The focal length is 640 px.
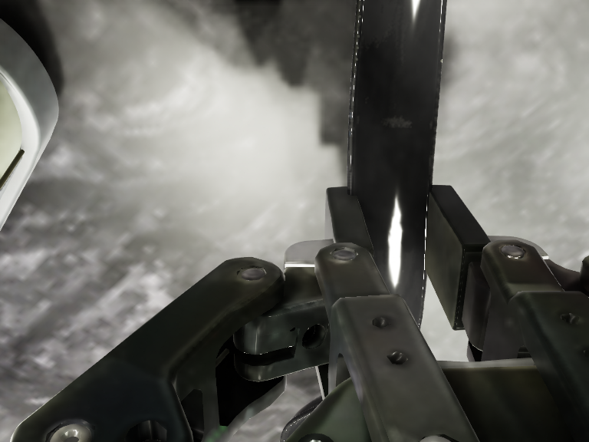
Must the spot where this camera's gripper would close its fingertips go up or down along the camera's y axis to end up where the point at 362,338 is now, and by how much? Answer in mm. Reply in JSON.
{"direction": "down", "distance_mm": 18}

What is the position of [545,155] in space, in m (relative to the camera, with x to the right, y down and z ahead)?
(0.080, -0.021, 0.204)

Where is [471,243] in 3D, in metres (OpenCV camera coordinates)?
(0.038, 0.005, 0.138)

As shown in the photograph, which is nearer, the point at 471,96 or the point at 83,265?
the point at 471,96

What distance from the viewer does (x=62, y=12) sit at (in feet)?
0.56

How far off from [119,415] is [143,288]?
0.460 feet

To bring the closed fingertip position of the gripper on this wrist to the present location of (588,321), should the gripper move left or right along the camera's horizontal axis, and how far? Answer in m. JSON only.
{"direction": "right", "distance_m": 0.021}

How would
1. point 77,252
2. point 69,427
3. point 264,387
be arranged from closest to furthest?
point 69,427
point 264,387
point 77,252

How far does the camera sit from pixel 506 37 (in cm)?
18.2

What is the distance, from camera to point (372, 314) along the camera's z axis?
0.330 ft

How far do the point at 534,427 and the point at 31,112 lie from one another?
0.427ft

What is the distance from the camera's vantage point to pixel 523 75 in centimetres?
18.9

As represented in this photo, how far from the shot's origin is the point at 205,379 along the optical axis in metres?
0.11

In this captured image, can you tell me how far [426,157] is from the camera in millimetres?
161

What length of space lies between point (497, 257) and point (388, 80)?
0.05m

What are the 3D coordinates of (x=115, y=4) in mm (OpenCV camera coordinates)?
(-47, -57, 170)

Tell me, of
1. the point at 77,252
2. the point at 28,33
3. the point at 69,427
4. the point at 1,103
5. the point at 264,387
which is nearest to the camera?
the point at 69,427

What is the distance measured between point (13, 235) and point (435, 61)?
0.14 meters

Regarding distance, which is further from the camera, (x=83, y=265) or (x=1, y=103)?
(x=83, y=265)

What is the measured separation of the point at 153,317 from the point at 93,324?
0.440 ft

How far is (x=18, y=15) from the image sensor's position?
0.17 m

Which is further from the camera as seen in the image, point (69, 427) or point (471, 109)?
point (471, 109)

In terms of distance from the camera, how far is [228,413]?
12.0cm

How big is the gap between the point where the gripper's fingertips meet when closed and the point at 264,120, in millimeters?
48

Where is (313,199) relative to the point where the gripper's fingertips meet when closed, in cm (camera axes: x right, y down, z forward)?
(-1.8, -0.6, 3.4)

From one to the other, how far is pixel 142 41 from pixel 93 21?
0.01 meters

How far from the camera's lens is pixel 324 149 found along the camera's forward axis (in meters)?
0.20
